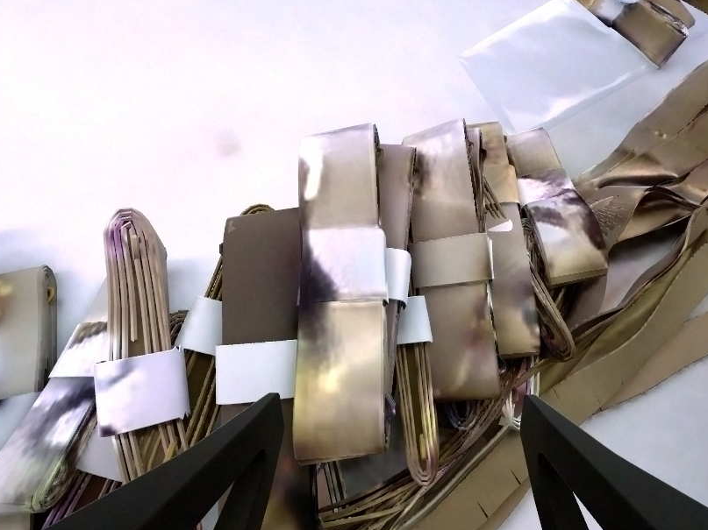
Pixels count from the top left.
Work out how long the wrapped strap at (338, 371) is. Tell me briefly. -> It's about 0.180 meters long.
I'm curious how wide the wrapped strap at (338, 371) is. Tell me briefly. -> That'd be about 0.049 meters.
Pick the nearer of the wrapped strap at (338, 371) and the flat clear plastic bag at (575, 49). Tell me briefly. -> That's the wrapped strap.
